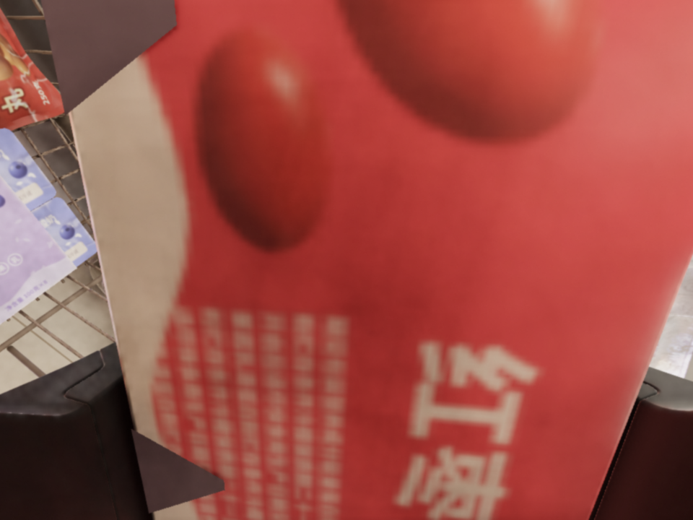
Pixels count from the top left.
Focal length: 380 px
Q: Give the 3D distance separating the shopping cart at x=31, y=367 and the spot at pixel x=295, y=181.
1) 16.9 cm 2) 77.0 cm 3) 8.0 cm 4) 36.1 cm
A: 4
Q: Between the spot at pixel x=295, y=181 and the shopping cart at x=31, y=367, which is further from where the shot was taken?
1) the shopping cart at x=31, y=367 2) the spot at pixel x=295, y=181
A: 1
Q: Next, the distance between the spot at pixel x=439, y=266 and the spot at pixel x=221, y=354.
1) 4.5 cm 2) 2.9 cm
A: 2
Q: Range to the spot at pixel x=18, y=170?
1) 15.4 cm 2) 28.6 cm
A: 2
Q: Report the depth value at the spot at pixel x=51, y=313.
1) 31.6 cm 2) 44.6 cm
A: 1
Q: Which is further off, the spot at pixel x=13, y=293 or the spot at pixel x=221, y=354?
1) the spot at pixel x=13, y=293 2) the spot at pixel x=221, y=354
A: 1
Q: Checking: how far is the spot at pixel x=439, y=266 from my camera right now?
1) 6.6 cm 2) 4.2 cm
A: 2
